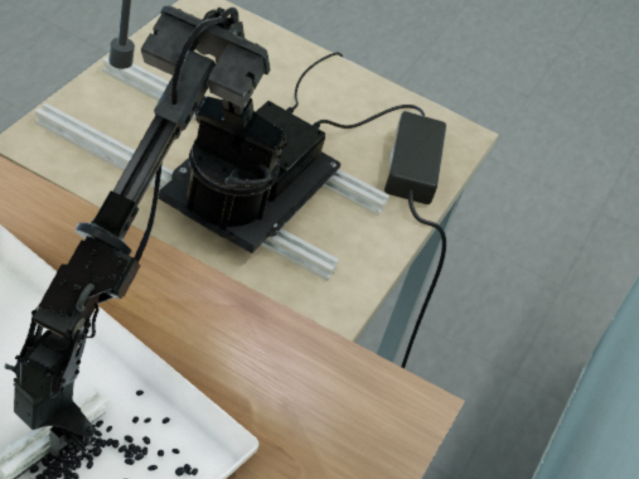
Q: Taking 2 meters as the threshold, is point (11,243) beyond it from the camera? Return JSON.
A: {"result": false}
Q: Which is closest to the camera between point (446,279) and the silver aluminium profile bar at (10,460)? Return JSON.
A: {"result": "silver aluminium profile bar at (10,460)"}
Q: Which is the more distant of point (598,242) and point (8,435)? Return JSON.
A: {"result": "point (598,242)"}
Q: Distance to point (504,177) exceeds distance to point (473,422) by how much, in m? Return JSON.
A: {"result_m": 0.54}
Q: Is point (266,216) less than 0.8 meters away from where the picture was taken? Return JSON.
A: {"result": false}
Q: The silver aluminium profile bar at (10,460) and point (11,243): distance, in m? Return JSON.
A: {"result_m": 0.27}
